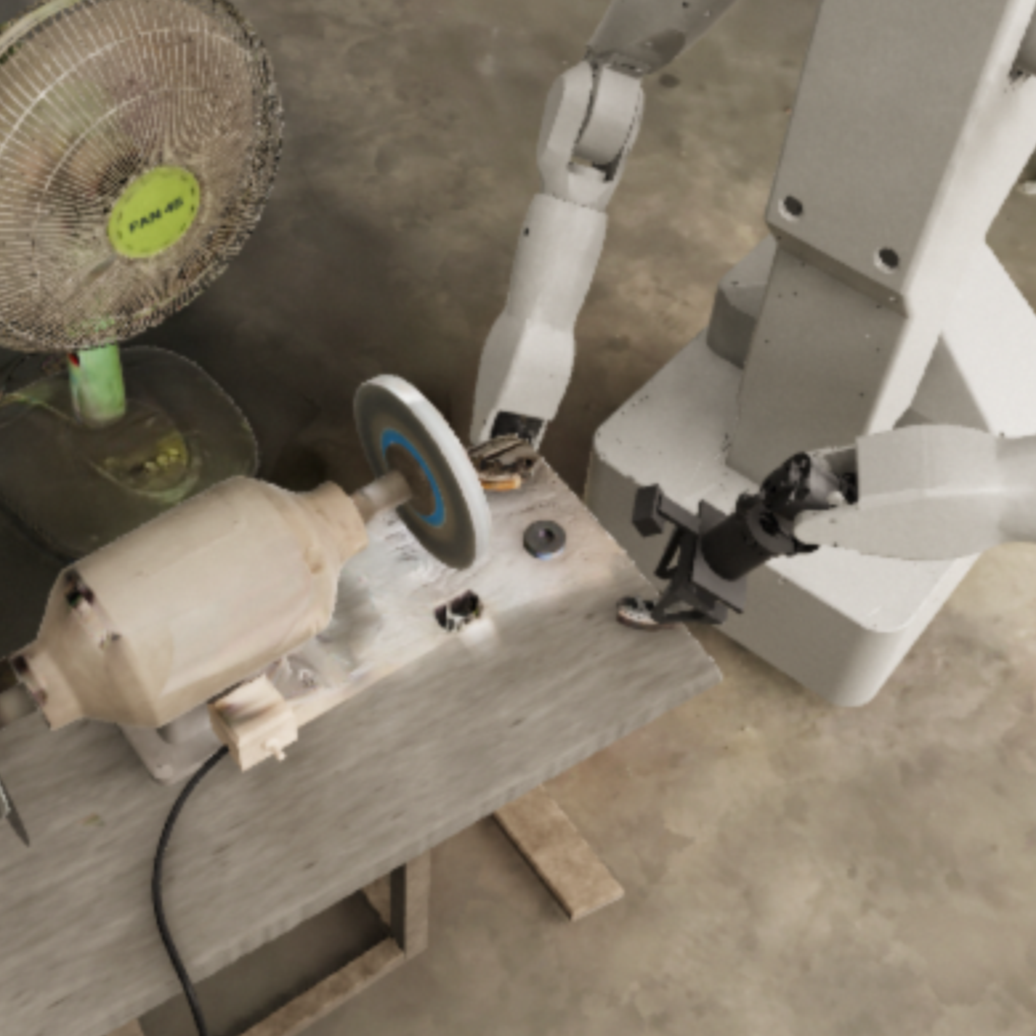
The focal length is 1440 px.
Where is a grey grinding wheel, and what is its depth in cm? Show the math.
Position in the image: (436, 482)
Edge pixels: (361, 382), (454, 568)
Apparent size = √((454 - 361)² + (568 - 382)²) = 208 px
True size ≈ 20.5 cm
Distance = focal length · true size / apparent size = 1440 · 20.5 / 208 = 141.9 cm
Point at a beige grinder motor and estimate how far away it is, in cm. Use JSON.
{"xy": [189, 649], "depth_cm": 122.8}
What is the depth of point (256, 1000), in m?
1.72
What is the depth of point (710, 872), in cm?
186.8
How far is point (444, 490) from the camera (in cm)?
134.7
